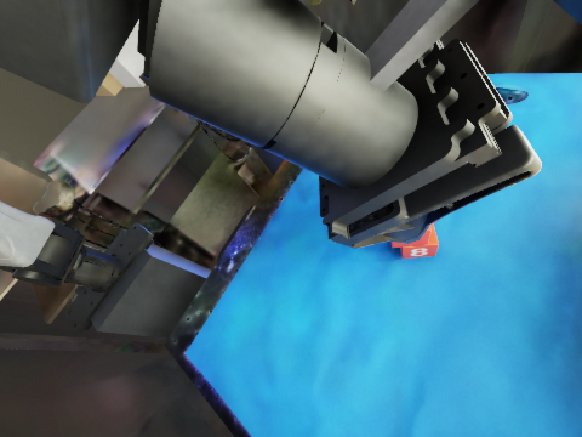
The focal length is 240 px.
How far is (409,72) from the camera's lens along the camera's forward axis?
0.124 metres

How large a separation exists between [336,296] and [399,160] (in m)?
0.178

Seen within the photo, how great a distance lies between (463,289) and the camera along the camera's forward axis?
21.6 centimetres

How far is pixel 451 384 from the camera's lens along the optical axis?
0.188 metres

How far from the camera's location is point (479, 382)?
0.183 m

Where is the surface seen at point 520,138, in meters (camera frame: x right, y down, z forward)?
(0.089, -0.031, 0.096)

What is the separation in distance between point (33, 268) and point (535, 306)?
20.83 inches

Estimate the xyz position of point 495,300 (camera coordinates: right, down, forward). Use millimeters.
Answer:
(168, 67, 203)

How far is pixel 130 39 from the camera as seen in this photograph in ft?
2.688

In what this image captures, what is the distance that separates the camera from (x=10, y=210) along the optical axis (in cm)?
26.5

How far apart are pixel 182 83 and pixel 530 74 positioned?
0.397 meters

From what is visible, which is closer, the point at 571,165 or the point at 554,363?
the point at 554,363

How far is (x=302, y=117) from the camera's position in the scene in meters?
0.092

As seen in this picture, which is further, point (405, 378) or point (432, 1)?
point (405, 378)

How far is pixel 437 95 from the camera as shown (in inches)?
4.14

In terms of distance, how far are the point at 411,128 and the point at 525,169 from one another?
44 mm

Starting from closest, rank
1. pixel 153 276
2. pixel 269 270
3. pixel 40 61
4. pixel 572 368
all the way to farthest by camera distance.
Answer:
pixel 40 61 < pixel 572 368 < pixel 269 270 < pixel 153 276

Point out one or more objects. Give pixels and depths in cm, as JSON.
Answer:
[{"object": "red cube", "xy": [423, 249], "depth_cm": 22.3}]
